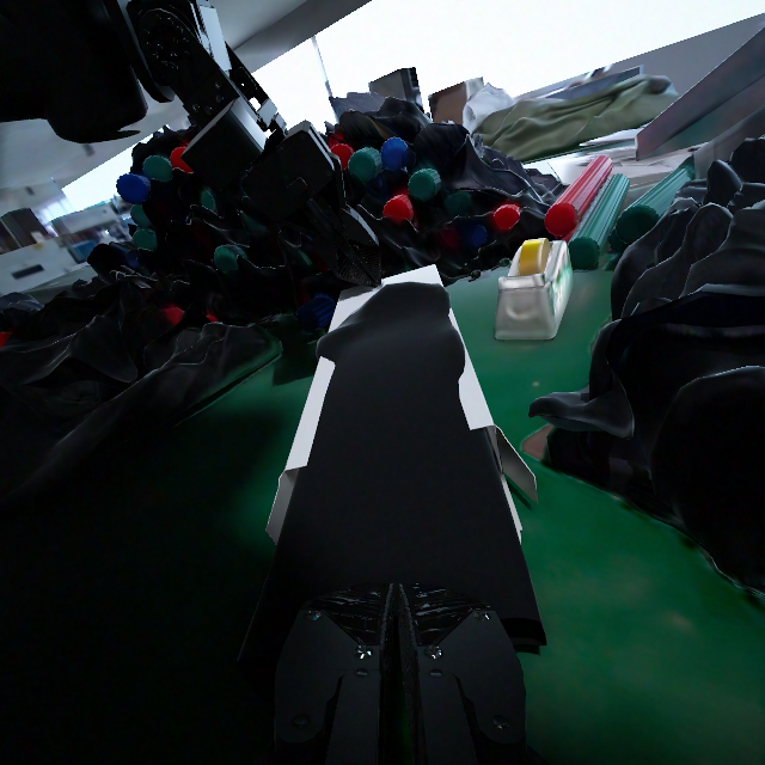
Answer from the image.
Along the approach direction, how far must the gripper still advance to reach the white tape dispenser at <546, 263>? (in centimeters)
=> Roughly 16.6 centimeters.
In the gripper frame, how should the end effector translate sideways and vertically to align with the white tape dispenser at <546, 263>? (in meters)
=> 0.143 meters to the right, 0.225 meters up.
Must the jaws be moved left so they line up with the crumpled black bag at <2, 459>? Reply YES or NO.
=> YES.
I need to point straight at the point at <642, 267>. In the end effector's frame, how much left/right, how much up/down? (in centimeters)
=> 15.9 centimeters to the right, 17.2 centimeters up.
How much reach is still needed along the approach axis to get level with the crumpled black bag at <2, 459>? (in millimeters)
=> Roughly 211 millimeters.
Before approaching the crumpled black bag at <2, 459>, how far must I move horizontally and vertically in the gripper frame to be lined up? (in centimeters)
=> 38.4 centimeters to the left, 4.3 centimeters up.
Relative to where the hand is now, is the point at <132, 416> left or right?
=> Left.
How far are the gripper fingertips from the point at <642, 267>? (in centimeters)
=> Roughly 24.3 centimeters.
